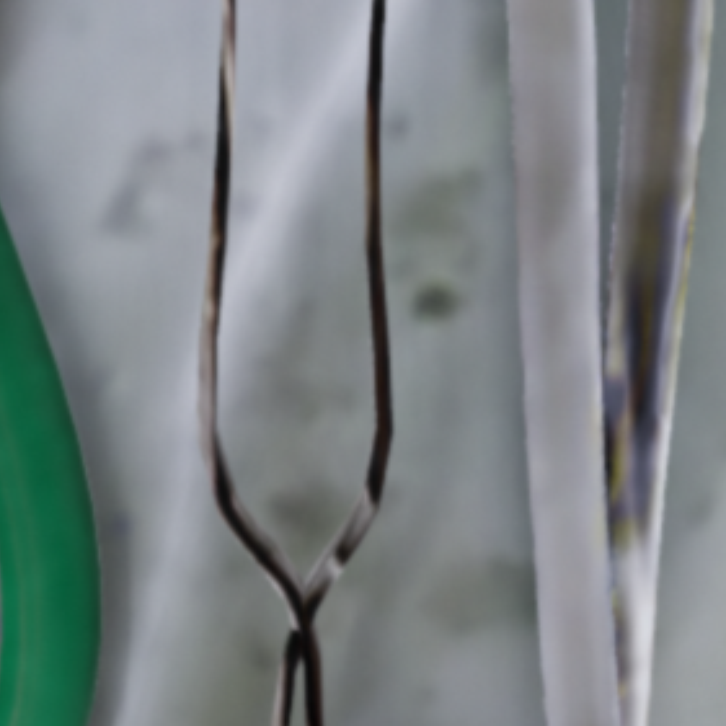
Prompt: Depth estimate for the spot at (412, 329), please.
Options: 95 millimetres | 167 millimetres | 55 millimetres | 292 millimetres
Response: 167 millimetres

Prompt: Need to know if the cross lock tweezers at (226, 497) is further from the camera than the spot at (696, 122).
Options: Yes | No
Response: No

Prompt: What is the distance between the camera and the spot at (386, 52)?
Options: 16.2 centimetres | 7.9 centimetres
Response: 16.2 centimetres

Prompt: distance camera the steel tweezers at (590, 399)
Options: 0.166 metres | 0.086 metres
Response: 0.166 metres

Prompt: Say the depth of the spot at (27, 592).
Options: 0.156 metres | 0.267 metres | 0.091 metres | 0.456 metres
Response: 0.156 metres

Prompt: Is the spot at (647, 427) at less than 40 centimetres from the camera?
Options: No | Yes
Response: Yes

